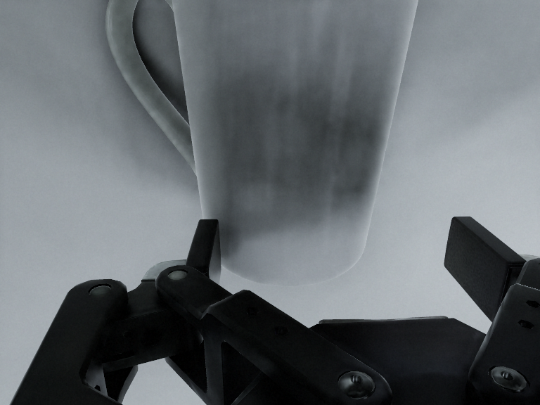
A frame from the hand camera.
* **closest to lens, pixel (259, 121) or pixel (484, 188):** pixel (259, 121)
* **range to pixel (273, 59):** 116 mm
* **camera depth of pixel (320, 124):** 126 mm
